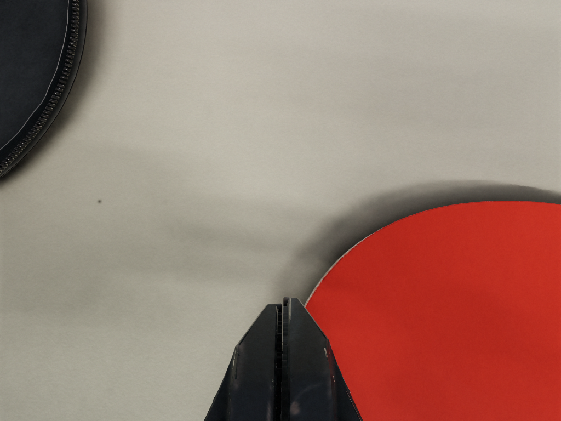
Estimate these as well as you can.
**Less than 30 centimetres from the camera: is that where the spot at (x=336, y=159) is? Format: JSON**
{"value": true}

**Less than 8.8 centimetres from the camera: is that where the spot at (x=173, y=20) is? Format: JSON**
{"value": false}

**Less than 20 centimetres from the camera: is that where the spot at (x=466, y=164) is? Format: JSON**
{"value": true}

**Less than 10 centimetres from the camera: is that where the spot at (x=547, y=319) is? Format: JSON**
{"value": false}

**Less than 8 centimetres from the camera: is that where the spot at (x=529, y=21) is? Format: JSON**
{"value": false}

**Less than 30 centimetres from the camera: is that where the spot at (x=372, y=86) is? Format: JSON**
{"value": true}

